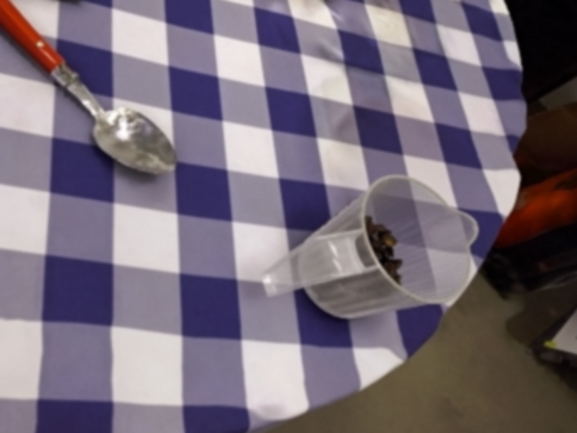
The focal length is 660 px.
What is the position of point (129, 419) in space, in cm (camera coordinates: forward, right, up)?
(38.0, -9.3, -11.6)

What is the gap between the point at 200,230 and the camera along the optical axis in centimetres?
45.5

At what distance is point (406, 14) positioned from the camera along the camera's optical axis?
2.232ft

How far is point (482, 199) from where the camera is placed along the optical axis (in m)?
0.63

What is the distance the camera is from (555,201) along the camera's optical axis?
154.0 cm

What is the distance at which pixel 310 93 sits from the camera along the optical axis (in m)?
0.56

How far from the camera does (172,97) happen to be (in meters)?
0.48

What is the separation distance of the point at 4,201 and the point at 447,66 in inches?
18.17

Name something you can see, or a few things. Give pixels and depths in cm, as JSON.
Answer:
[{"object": "red handled spoon", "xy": [151, 146], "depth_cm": 44.3}, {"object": "clear measuring cup", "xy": [423, 217], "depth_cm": 47.9}, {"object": "bag", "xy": [525, 250], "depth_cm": 161.7}]

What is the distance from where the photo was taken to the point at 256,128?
517 mm

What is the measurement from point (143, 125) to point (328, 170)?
16.2 centimetres

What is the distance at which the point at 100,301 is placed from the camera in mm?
396

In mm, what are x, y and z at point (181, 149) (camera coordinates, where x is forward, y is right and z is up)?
(471, -79, 49)
